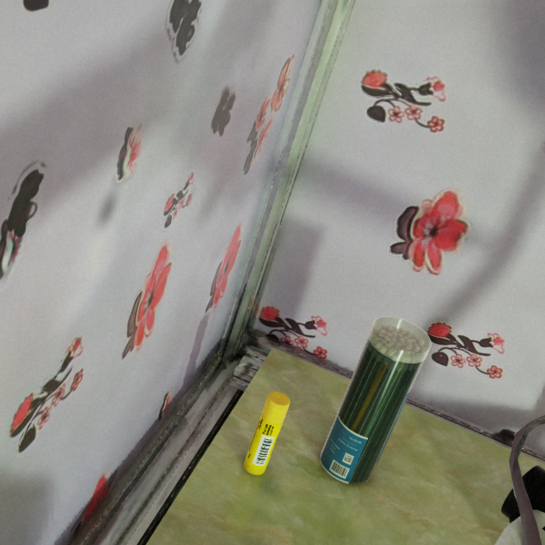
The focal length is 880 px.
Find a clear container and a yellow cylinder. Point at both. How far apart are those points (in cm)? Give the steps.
Clear container: pixel (366, 398), depth ≈ 98.8 cm
Yellow cylinder: pixel (264, 429), depth ≈ 98.0 cm
Gap in the image plane ≈ 11.9 cm
Depth gap = 98.8 - 98.0 = 0.8 cm
Total distance = √(gap in the image plane² + depth gap²) = √(11.9² + 0.8²) = 11.9 cm
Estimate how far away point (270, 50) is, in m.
0.918
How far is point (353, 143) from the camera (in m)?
1.147
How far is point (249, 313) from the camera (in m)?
1.279
